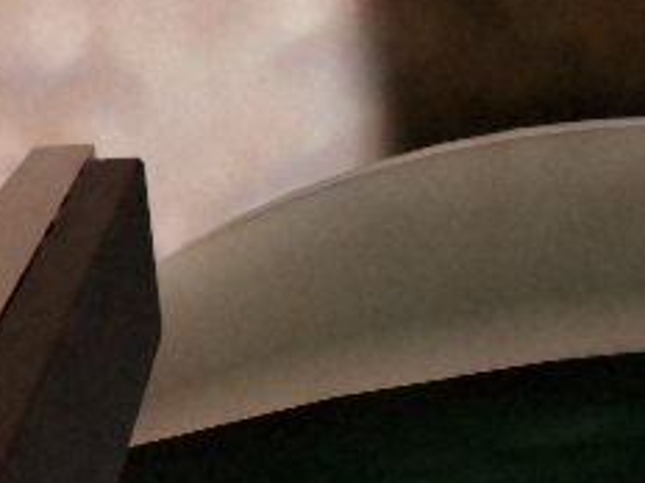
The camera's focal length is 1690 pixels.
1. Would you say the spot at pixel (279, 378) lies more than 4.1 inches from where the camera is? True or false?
true
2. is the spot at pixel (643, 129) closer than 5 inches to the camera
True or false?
false
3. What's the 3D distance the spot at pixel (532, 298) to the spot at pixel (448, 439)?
Straight line: 2.4 inches.
